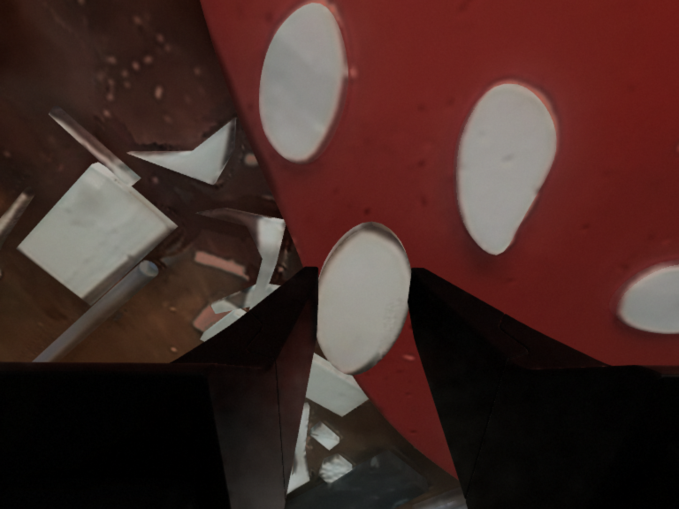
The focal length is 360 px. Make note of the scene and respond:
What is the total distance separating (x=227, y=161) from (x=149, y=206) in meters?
0.038

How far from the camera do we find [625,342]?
15.8 cm

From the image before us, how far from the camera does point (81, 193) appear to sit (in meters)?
0.141

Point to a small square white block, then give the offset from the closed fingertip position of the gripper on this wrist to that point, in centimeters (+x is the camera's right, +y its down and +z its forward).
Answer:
(86, 226), offset (-11.1, -2.0, 3.9)

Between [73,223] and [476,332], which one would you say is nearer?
[476,332]

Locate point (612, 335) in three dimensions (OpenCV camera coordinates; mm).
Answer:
(120, 36, 157)

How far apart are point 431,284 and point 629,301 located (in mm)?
109

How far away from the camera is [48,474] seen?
3.8 centimetres

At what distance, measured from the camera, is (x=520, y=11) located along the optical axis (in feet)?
0.347

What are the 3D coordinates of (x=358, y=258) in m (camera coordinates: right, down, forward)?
(0.005, 0.001, 0.101)

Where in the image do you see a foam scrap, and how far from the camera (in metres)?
(209, 170), 0.139 metres

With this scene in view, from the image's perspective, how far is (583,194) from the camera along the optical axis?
0.130m

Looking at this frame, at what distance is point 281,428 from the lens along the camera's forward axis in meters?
0.064

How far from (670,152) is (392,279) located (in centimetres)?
10.8

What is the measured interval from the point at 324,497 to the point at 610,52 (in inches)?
10.27

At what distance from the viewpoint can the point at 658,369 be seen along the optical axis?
3.4cm

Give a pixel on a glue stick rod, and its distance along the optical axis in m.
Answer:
(113,300), 0.159 m

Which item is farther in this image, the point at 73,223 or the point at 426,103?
the point at 73,223

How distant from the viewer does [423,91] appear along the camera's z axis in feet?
0.382

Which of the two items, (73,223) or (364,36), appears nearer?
(364,36)
